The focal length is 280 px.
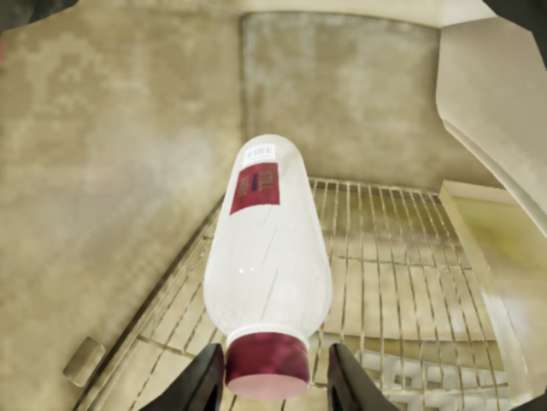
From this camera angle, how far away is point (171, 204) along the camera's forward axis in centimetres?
17.5

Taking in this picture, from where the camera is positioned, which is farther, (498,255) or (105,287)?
(498,255)

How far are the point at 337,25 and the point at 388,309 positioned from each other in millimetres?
300

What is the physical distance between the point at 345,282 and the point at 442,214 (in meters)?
0.179

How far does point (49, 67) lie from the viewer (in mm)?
71

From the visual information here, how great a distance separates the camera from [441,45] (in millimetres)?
185

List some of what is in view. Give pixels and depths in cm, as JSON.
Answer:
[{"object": "bottle", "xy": [284, 248], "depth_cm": 10.6}, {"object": "wire rack", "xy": [355, 259], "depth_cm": 18.5}]

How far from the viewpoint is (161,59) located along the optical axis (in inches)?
5.39

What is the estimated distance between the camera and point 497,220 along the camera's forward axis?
0.666 feet

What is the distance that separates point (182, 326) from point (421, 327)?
0.270 meters

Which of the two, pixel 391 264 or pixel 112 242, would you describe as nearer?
pixel 112 242

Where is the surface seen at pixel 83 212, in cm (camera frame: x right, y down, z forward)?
(-8.4, 0.3, 10.2)

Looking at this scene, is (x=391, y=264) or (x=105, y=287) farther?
(x=391, y=264)

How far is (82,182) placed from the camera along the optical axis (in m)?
0.100

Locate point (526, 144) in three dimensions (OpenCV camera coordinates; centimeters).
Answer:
(11.5, -2.8, 8.6)

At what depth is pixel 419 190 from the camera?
0.867ft

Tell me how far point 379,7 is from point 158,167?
19.2 centimetres

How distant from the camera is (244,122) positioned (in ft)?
0.938
